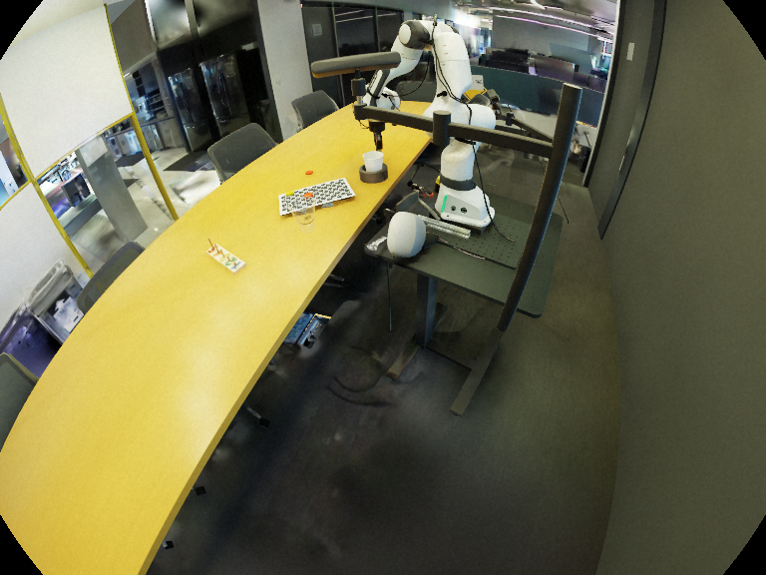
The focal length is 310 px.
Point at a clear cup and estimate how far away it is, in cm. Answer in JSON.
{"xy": [304, 206], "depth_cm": 102.2}
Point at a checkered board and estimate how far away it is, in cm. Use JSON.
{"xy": [342, 192], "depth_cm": 117.9}
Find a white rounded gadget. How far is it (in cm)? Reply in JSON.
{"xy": [404, 243], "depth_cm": 90.3}
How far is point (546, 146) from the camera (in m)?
0.414
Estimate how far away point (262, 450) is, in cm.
143.0
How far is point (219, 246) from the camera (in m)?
1.012
